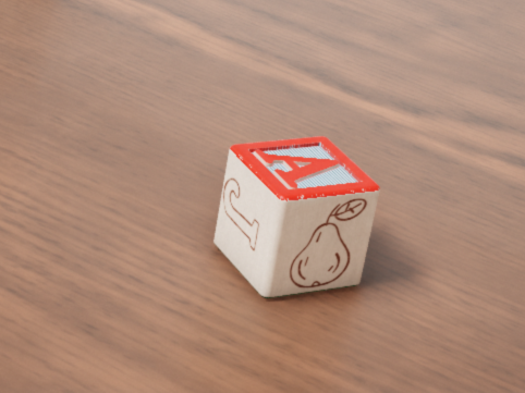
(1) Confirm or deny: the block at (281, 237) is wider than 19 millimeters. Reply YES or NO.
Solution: YES
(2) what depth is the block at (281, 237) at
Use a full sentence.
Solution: The camera sees the block at (281, 237) at a depth of 463 millimeters.
